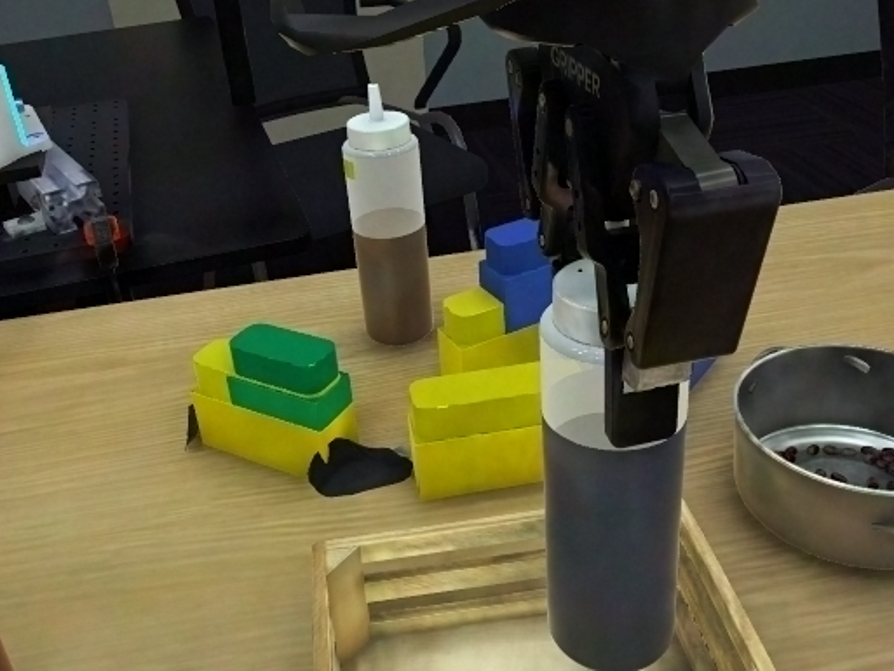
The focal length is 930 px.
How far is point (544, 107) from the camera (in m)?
0.274
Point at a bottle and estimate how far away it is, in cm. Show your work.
Location: (605, 596)
Opposite edges: (543, 488), (682, 484)
Span in the image = √((682 − 543)² + (488 − 484)²) = 139 px
Real span ≈ 4.7 cm
Depth = focal length × real span ÷ span in the image = 930 × 4.7 ÷ 139 = 31.4 cm
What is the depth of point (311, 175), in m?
1.750
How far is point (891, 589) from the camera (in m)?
0.423
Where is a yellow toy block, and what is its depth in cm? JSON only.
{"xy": [277, 445], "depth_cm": 52.0}
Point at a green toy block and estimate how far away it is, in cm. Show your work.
Location: (274, 344)
Opposite edges: (231, 357), (351, 394)
Span in the image = √((351 − 231)² + (394 − 357)²) = 126 px
Real span ≈ 6.8 cm
Depth = focal length × real span ÷ span in the image = 930 × 6.8 ÷ 126 = 50.2 cm
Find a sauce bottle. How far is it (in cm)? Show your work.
Location: (391, 215)
Opposite edges: (353, 244), (426, 238)
Span in the image = √((426 − 353)² + (244 − 238)²) = 73 px
Real span ≈ 4.8 cm
Depth = focal length × real span ÷ span in the image = 930 × 4.8 ÷ 73 = 61.2 cm
